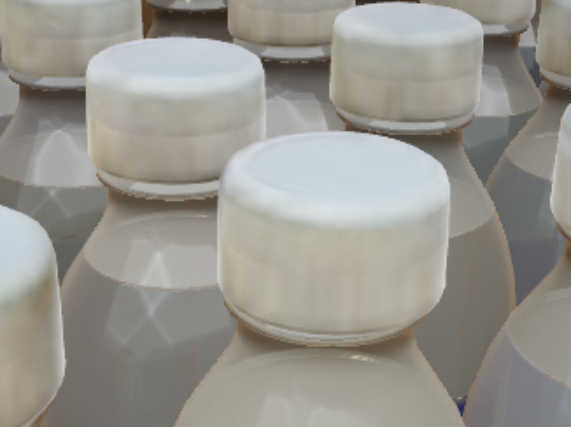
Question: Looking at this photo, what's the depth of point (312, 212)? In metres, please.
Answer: Somewhere near 0.142 m.

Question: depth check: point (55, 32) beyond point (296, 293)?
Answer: Yep

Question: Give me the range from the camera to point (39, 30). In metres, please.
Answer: Depth: 0.249 m.

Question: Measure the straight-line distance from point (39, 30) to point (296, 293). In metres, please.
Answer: approx 0.127 m

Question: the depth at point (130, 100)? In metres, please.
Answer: The depth is 0.191 m.

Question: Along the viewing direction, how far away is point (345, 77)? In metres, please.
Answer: It's roughly 0.233 m from the lens.

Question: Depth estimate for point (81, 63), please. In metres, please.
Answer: It's about 0.252 m away.

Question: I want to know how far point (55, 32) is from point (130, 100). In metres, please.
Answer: It comes to 0.066 m.

